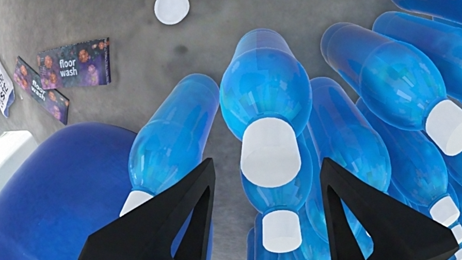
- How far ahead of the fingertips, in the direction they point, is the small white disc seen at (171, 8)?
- About 24.4 centimeters along the axis.
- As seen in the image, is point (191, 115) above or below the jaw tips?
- In the image, point (191, 115) is above the jaw tips.
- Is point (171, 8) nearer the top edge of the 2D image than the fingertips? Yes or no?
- Yes.
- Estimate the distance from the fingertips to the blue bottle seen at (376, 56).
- I'd put it at 13.2 centimeters.
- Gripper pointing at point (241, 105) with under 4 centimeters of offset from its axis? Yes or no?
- yes
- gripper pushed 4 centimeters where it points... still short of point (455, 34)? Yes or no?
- yes
